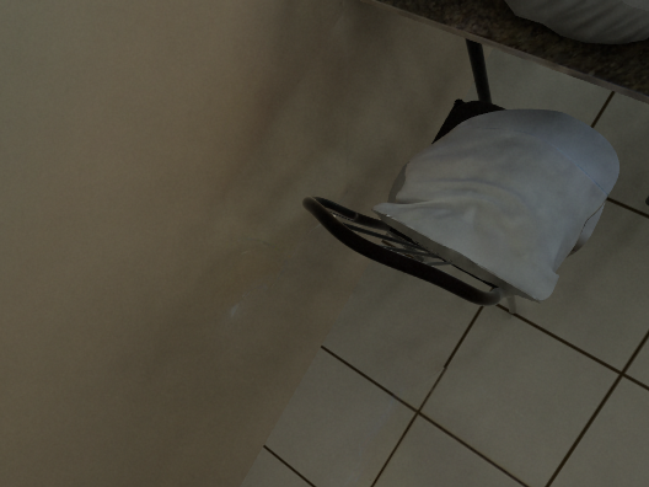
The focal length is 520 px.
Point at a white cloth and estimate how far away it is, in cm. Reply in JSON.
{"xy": [451, 204], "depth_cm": 85.6}
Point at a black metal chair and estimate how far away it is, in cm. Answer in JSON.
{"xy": [358, 245], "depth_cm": 71.1}
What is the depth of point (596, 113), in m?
1.53
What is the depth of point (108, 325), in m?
0.87
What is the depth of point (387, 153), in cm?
141.7
